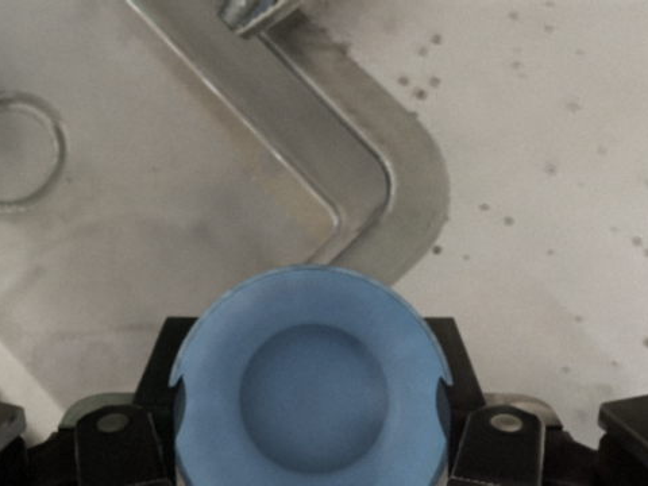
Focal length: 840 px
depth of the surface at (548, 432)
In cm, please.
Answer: 13.1 cm
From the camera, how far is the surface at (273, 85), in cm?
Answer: 25.9 cm
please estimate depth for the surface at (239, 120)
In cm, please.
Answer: 30.4 cm
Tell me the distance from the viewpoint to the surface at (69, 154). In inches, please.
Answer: 11.8 in
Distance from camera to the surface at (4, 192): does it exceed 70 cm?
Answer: No
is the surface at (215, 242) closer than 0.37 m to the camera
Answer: Yes
